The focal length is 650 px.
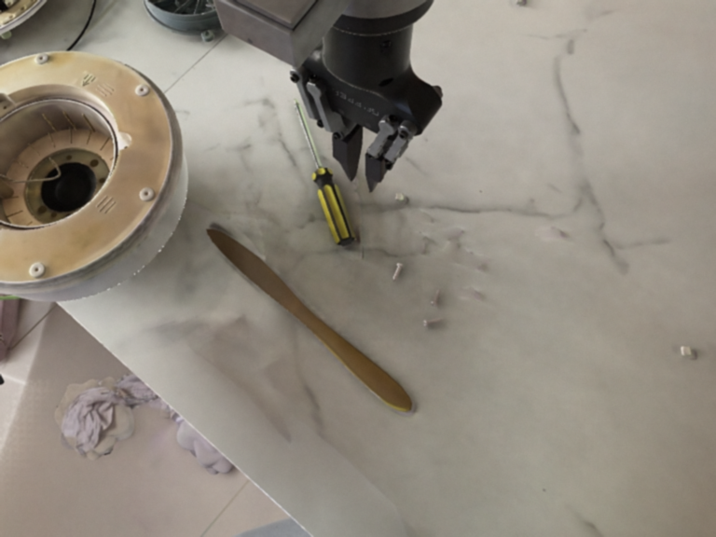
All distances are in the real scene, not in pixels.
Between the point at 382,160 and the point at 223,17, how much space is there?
192 mm

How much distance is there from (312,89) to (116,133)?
0.530 ft

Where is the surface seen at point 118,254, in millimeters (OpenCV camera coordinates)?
(-160, -10, 436)

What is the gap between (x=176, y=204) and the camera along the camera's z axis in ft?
1.548

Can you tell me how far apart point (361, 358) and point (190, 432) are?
3.177 feet

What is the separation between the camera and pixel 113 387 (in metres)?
1.397

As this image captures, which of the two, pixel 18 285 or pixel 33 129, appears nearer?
pixel 18 285

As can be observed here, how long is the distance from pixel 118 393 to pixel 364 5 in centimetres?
127.7

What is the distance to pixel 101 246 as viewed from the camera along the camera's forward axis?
0.429m

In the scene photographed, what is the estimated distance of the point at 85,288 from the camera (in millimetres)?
451

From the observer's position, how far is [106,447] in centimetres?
135.2

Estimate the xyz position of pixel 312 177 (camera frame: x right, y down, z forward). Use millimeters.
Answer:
(-38, -76, 541)

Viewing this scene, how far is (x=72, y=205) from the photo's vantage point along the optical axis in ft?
1.625

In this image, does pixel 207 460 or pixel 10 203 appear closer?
pixel 10 203

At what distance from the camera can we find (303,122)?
0.559 m

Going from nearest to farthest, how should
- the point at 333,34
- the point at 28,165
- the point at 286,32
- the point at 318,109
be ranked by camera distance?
1. the point at 286,32
2. the point at 333,34
3. the point at 318,109
4. the point at 28,165

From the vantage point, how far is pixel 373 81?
1.168 feet
